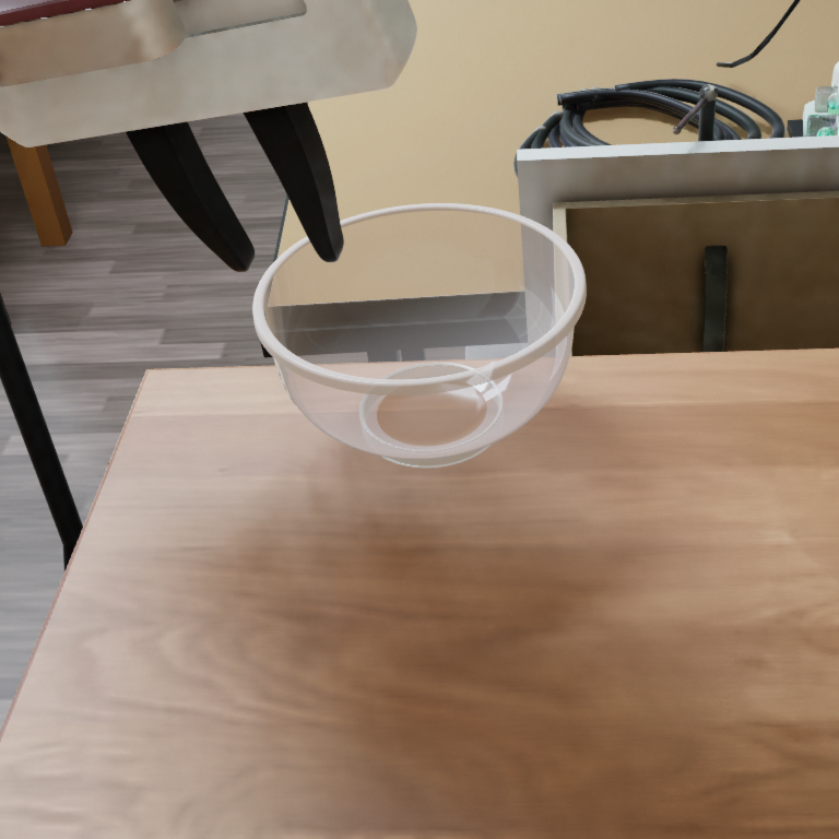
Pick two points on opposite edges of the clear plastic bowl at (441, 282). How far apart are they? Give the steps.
Real size ≈ 15.6 cm
Opposite edges: (289, 397), (575, 254)
Size in pixels = √((575 − 289)² + (397 − 254)²) = 320 px
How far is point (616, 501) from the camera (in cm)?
58.9
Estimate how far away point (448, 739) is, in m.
0.49
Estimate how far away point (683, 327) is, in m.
1.00
